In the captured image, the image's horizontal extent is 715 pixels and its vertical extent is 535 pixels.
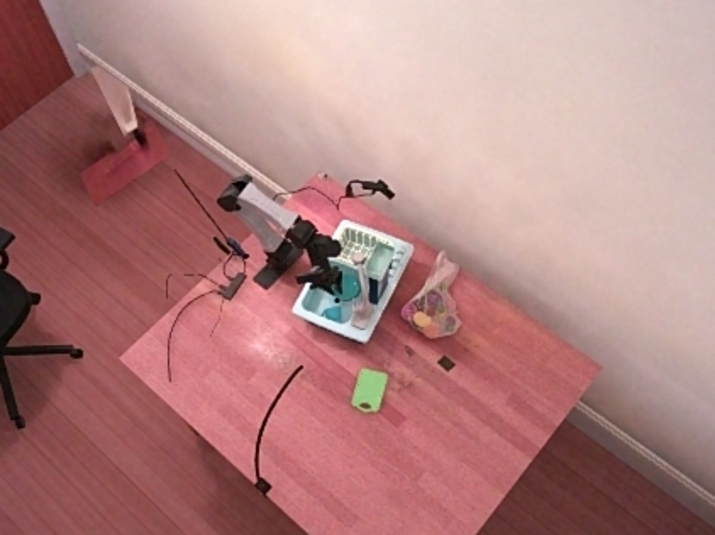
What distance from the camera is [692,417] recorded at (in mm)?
2437

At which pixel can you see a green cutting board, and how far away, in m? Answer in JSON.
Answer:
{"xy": [371, 388], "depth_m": 2.336}

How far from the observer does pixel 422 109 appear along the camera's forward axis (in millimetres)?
2285

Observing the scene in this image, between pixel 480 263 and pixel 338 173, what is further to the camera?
pixel 338 173

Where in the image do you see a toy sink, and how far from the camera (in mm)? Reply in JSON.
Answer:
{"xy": [317, 303], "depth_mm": 2449}

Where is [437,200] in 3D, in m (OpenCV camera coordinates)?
(0.276, -0.229, 2.583)

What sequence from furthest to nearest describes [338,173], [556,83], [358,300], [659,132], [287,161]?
[287,161] > [338,173] > [358,300] > [556,83] > [659,132]

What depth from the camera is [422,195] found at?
2628mm

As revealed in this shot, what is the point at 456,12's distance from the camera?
6.279 feet

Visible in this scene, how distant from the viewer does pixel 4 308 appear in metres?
2.80

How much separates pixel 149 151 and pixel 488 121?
7.245 feet

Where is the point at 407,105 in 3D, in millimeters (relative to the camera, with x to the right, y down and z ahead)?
(153, -498, 2326)

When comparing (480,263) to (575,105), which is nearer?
(575,105)

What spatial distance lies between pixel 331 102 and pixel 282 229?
59.3 cm

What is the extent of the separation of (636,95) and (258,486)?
146.8 cm

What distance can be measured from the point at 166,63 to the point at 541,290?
1.94 m

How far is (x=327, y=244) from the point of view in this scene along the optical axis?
88.08 inches

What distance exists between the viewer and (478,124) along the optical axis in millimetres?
2155

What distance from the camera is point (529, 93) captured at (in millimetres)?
1935
